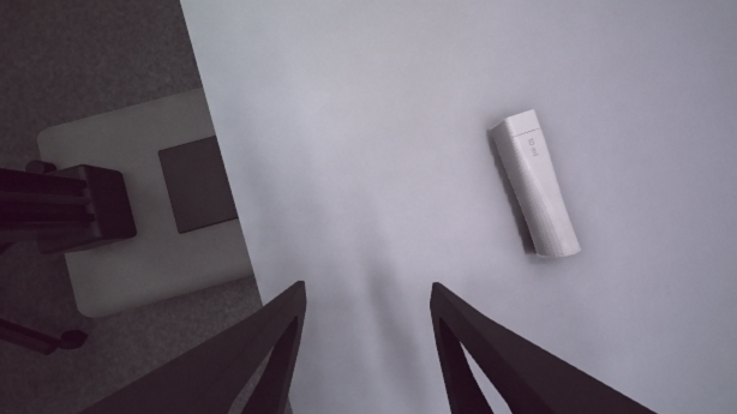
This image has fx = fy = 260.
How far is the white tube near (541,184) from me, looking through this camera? Roughly 0.149 m.
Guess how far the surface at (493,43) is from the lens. About 0.174 m.
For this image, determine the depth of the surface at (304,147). About 0.169 m from the camera.
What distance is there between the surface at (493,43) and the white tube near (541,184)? Around 0.101 m, point to point.
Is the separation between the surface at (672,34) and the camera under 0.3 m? Yes.
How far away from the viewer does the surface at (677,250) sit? It's 0.170 m away.
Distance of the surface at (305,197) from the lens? Roughly 0.167 m from the viewpoint.
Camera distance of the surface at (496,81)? Maybe 0.173 m.
